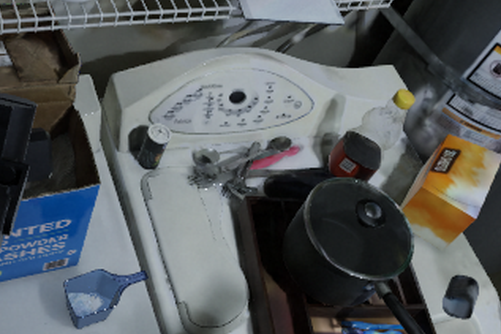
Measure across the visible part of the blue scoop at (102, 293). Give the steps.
Physical size ≈ 13.2 cm
Edge pixels: (66, 306), (148, 277)
Size in pixels = sqrt((148 - 66)^2 + (306 - 277)^2) = 87 px
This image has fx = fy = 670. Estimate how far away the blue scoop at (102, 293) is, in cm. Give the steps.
Depth = focal length * physical size / size in pixels = 670 * 13.2 / 87 = 101.7 cm
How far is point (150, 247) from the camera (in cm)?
117.0
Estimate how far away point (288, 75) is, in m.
1.36
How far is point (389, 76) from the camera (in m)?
1.53
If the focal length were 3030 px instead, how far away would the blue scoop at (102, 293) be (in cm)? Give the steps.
Depth = focal length * physical size / size in pixels = 3030 * 13.2 / 87 = 459.7 cm
